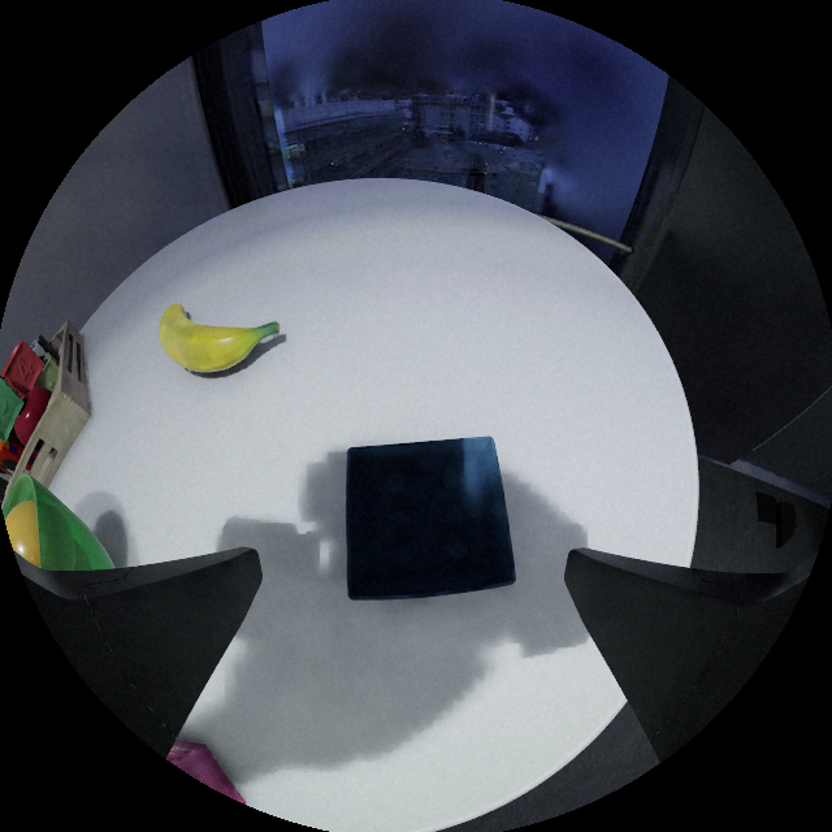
The straight-line distance between the gripper tips and the wooden crate at pixel (85, 416) is 370mm.
The straight-line distance between the gripper tips and the yellow banana at pixel (196, 346) is 208mm.
The straight-line distance between the gripper tips and the blue cube at pixel (445, 540) is 26mm.
The straight-line distance between the gripper tips and point (358, 289) is 238mm.
The straight-line distance between the gripper tips and point (352, 282) is 250mm.
The straight-line distance between the gripper tips and point (415, 534) is 25mm.
